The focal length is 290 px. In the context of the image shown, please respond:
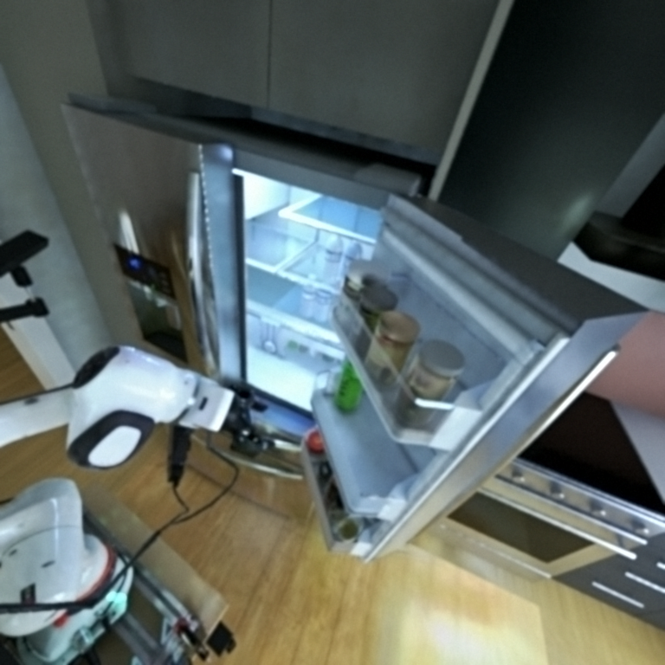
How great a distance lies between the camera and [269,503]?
1580mm

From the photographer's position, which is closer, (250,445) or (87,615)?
(250,445)

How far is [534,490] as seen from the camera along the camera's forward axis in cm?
119.3

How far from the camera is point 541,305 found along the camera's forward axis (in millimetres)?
327

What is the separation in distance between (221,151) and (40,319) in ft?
3.766

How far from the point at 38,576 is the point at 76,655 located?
393 millimetres

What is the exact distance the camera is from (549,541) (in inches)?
51.46

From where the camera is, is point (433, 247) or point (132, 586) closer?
point (433, 247)

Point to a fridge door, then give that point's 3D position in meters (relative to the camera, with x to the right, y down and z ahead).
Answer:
[185,183], at (-0.337, -0.343, 0.661)

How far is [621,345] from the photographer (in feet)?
4.456

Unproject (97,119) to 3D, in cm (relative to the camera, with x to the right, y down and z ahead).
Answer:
(-54.7, -49.5, 67.0)

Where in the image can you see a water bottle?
(336, 254)

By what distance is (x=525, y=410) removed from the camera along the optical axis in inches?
15.71

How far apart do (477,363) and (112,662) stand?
1.100 metres

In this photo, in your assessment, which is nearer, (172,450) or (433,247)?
(433,247)

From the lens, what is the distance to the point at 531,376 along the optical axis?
0.325 meters

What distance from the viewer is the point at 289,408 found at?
1206mm

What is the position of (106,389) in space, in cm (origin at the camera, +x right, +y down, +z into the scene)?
(-29.8, 7.5, 37.9)

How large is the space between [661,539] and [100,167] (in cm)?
229.9
